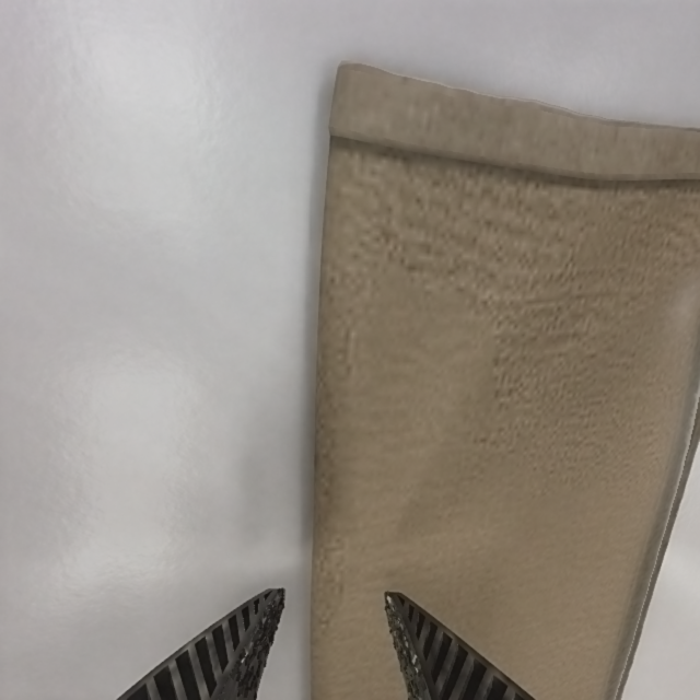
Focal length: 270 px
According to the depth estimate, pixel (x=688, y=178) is 0.086 metres from the camera.
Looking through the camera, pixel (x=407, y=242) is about 0.071 metres away.
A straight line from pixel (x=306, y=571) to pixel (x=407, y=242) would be 0.110 metres long.
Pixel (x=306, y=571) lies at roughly 0.093 metres from the camera.
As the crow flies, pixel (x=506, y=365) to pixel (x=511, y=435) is 0.025 metres.
